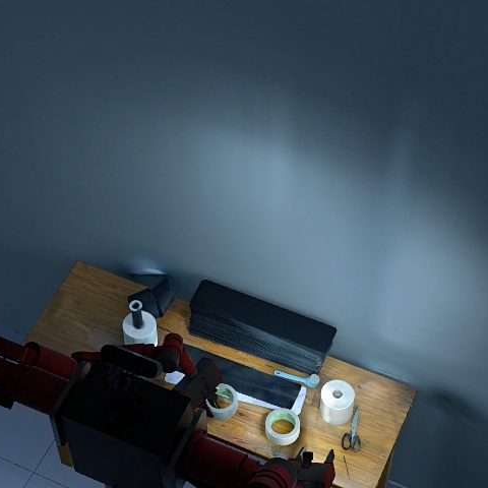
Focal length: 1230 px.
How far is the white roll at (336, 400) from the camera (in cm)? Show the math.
Real size ≈ 14.3 cm
Opposite edges: (335, 425), (338, 380)
Size in pixels = sqrt((338 - 335)^2 + (425 - 380)^2) = 45 px
Distance = focal length * real size / size in pixels = 1230 * 14.3 / 45 = 390.9 cm
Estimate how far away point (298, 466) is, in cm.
350.6
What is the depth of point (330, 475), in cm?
347.0
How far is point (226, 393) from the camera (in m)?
3.791
